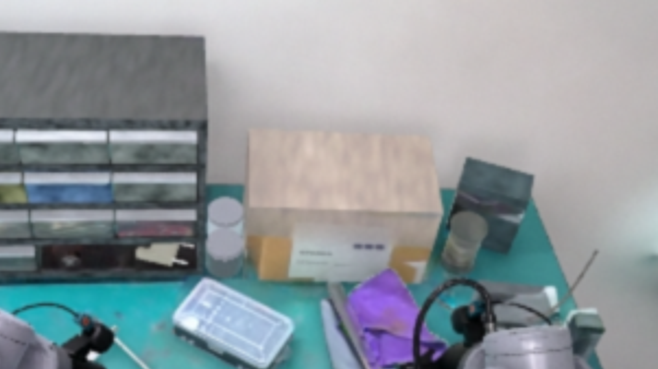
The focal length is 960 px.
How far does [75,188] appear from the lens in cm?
131.2

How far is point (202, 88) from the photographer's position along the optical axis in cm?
128.2

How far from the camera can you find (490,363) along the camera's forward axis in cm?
83.9

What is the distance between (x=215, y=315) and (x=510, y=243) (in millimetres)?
504

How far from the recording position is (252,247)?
142.7 cm

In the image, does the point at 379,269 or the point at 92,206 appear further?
the point at 379,269

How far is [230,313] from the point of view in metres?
1.376

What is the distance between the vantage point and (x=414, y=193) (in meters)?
1.414

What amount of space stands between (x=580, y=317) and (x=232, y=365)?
0.504m

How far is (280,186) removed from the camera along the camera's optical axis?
4.566 ft

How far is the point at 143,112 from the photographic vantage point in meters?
1.238

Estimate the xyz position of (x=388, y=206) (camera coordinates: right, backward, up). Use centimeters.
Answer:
(8.6, -139.0, -3.2)

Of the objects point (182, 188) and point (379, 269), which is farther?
point (379, 269)

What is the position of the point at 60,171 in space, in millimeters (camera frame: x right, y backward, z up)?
(-358, -1281, 17)

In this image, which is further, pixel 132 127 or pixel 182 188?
pixel 182 188

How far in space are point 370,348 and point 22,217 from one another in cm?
52.6

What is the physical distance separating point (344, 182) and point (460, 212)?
0.703 ft
